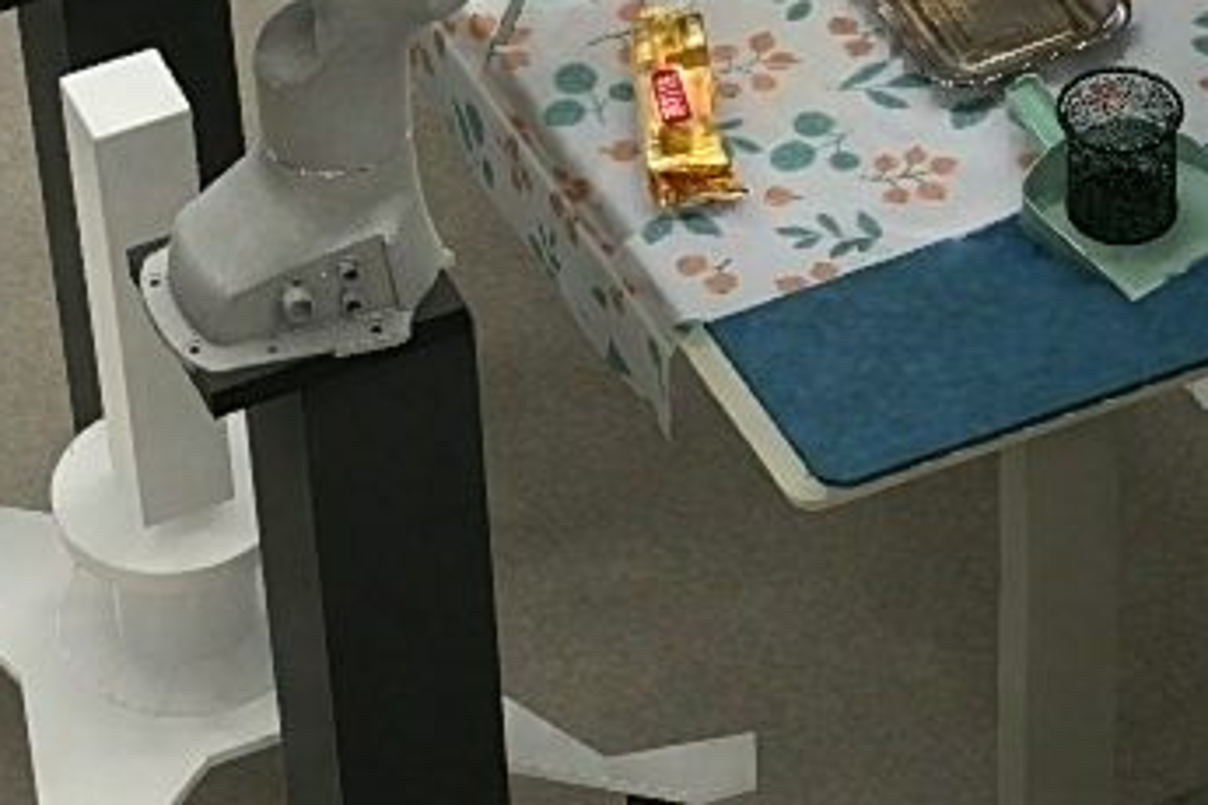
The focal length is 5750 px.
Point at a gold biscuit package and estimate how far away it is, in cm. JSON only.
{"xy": [684, 110], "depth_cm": 432.9}
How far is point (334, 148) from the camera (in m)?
4.108
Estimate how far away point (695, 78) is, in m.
4.356
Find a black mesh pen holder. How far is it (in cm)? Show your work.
Location: (1122, 215)
Endpoints: (1118, 67), (1118, 244)
Size in pixels = 244 - 67 = 177 px
Actual size ~ 13.0 cm
Distance = focal length * actual size / size in pixels = 5750 * 13.0 / 177 = 422.3 cm
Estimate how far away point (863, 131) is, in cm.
435.9
